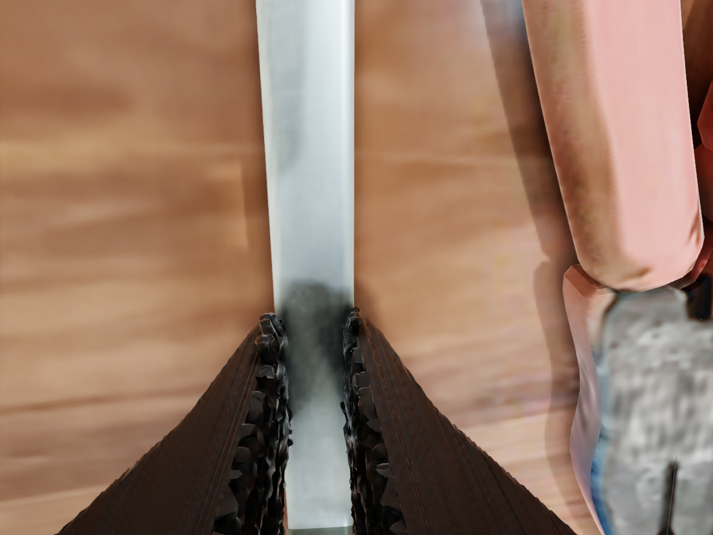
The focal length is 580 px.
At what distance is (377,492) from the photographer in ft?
0.184

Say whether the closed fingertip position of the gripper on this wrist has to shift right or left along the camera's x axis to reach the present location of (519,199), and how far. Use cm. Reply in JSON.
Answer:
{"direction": "right", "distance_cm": 3.7}

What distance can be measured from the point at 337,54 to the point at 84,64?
1.64 inches

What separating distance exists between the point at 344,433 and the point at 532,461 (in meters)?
0.056

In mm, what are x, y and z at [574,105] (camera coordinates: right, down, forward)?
(31, -23, 84)

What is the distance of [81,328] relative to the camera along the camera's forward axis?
0.358 ft

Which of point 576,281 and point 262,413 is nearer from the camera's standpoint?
point 262,413

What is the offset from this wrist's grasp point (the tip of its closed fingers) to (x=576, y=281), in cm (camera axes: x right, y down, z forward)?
(4.6, -1.0, 0.1)

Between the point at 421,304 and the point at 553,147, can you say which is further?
the point at 421,304

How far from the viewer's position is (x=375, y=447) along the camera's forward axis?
61 mm

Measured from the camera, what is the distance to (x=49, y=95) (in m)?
0.092

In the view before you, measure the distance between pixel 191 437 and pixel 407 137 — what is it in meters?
0.061

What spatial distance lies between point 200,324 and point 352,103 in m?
0.053

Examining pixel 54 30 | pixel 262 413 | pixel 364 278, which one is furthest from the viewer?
pixel 364 278

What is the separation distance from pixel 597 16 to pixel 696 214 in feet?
0.118

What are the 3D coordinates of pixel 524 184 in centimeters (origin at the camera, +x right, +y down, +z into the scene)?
(3.0, -1.5, 10.4)

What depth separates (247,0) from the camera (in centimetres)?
8.9

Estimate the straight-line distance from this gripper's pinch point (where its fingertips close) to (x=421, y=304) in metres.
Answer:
0.023

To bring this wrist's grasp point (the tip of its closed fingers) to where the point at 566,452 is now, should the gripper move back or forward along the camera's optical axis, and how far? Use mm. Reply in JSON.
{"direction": "forward", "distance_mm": 28}

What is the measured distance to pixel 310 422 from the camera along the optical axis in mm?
104

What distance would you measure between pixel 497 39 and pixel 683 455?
8.7 centimetres

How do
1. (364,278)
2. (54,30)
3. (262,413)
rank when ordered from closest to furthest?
(262,413) < (54,30) < (364,278)

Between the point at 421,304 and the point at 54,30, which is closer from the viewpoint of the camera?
the point at 54,30

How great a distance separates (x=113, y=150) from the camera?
0.316 ft

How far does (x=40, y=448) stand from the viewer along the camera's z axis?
120mm

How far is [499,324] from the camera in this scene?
11.6 cm

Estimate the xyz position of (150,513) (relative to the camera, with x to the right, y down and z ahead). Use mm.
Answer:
(-18, 21, 50)
